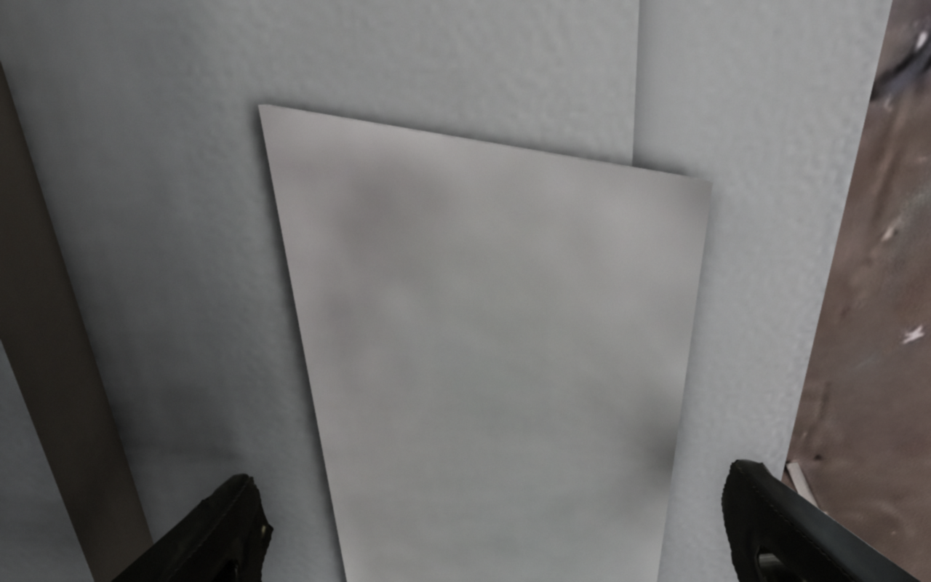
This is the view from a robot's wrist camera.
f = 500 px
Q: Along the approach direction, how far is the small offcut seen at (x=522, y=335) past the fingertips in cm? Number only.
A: 1.2
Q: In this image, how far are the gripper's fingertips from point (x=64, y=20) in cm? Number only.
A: 10.8
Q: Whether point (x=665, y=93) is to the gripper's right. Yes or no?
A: yes
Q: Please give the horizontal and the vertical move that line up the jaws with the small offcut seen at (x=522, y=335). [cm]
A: right 0.6 / up 2.9
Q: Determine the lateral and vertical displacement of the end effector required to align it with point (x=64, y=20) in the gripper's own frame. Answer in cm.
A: left 6.8 / up 8.0
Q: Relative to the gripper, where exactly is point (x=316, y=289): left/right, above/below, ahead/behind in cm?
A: left 3.2 / up 3.8 / forward 1.3
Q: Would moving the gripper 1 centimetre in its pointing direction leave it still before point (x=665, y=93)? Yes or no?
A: yes
